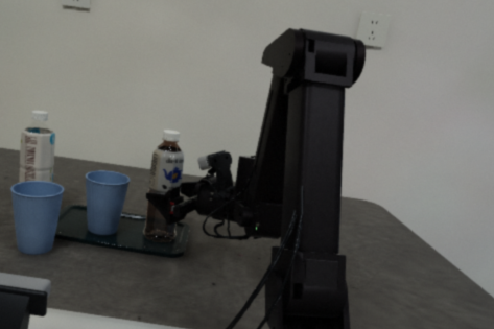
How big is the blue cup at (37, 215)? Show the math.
Actual size ≈ 12.6 cm
Endpoints: (37, 180), (37, 254)
Size in pixels = 254 - 180 = 74 px
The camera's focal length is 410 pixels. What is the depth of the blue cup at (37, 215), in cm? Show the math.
Depth = focal length × actual size / size in pixels = 410 × 12.6 / 74 = 69.8 cm
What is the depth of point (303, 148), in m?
0.441
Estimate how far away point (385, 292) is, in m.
0.705
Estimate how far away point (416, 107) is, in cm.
120.8
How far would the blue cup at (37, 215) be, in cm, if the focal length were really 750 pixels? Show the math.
Depth = focal length × actual size / size in pixels = 750 × 12.6 / 74 = 127.7 cm
